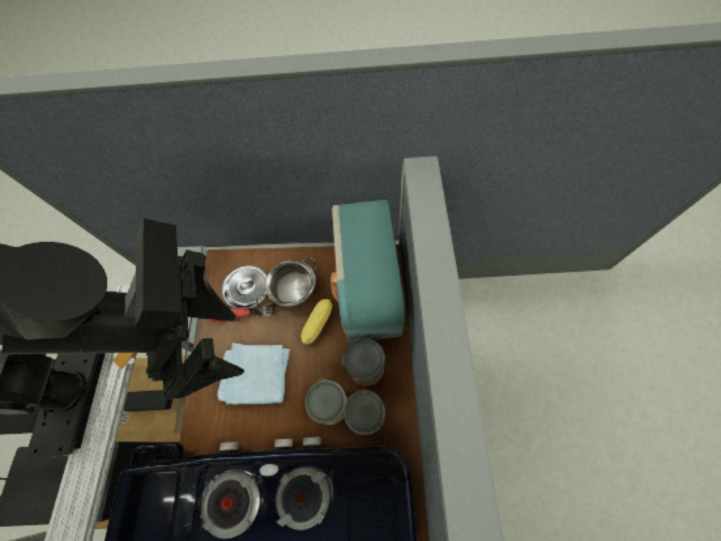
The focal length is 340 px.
- Distance of the light blue cloth at pixel (234,390) from the lens?
- approx. 58.7cm
- I'd like the distance from the camera to the spot at pixel (628,446).
- approx. 111.8cm
- Compute the norm of the vector from the silver metal pot at pixel (284,284) to the tomato sauce can at pixel (367,361).
- approx. 25.3cm
- How far away does the teal toy microwave at pixel (375,256) sit from the point where this was shot?
- approx. 52.6cm
- Which one is closer up, the tomato sauce can at pixel (367,361) or the silver metal pot at pixel (284,284)?
- the tomato sauce can
- If I'm looking through this camera, how far away is the yellow food at pixel (325,307)?
- approx. 62.9cm
- Nearer to camera: the spot at pixel (594,505), or the spot at pixel (276,378)?
- the spot at pixel (276,378)
- Which object has the greater depth, the dark blue toy stove at pixel (357,495) or the spot at pixel (161,309)?
- the dark blue toy stove at pixel (357,495)
